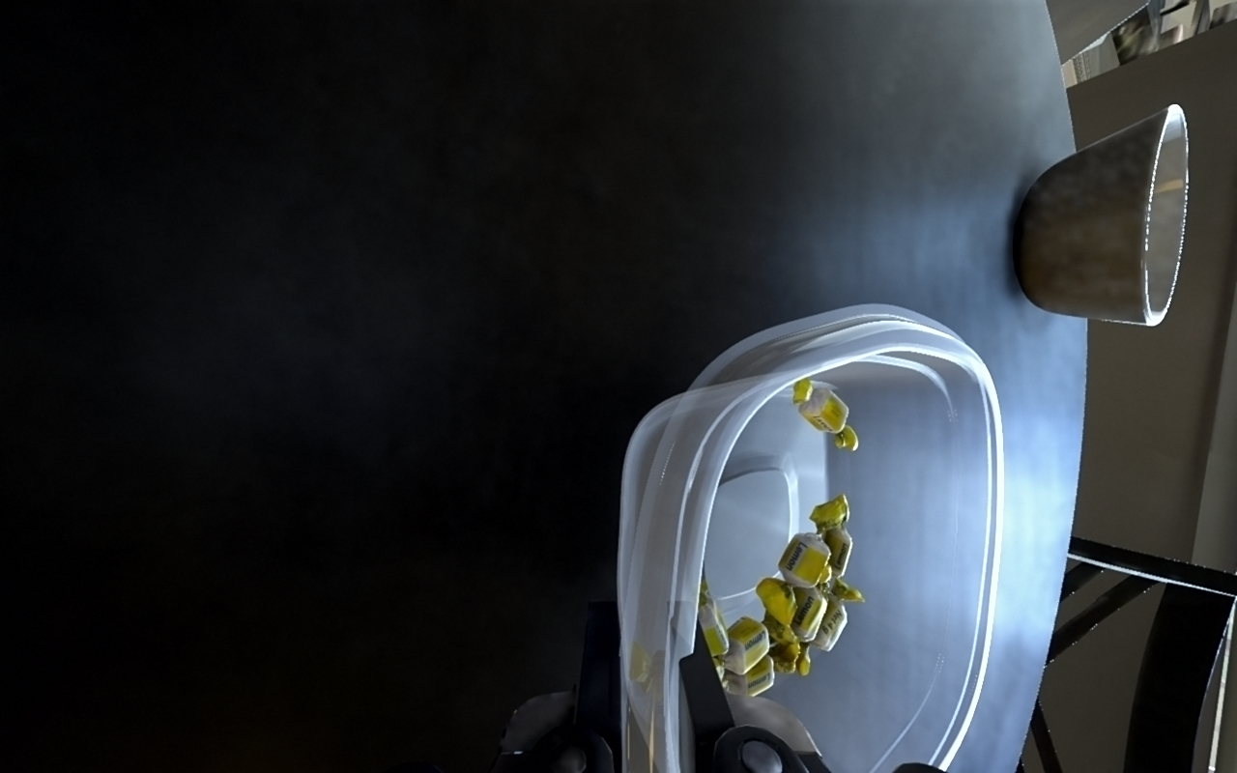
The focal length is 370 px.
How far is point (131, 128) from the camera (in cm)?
8.6
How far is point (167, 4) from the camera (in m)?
0.087
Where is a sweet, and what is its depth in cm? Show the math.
Location: (802, 573)
Opposite edges: (769, 612), (840, 502)
Apparent size = √((840 - 769)² + (612 - 502)²) = 131 px
Real size ≈ 5.9 cm
Depth = focal length · real size / apparent size = 370 · 5.9 / 131 = 16.7 cm
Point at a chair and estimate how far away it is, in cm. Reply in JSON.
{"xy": [1196, 599], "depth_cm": 48.5}
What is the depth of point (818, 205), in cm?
20.6
